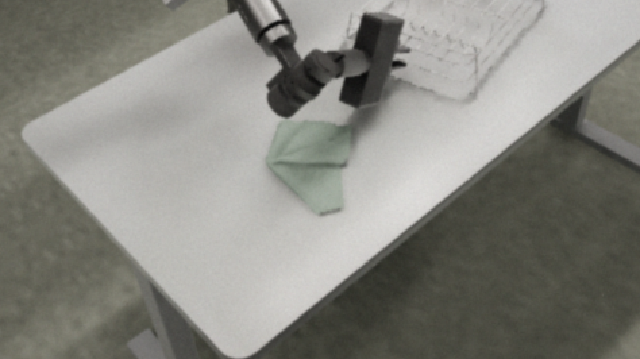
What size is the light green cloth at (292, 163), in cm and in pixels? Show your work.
Physical size ≈ 13.4 cm
Edge pixels: (266, 161), (341, 169)
Size in the image = √((341 − 266)² + (169 − 161)²) = 75 px
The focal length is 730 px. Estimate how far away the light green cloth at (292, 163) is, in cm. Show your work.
Depth = focal length × physical size ÷ size in the image = 730 × 13.4 ÷ 75 = 130.4 cm
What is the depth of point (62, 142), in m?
1.39
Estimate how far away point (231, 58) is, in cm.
154.4
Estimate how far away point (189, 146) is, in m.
1.36
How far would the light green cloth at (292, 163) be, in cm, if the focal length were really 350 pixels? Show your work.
Depth = focal length × physical size ÷ size in the image = 350 × 13.4 ÷ 75 = 62.5 cm
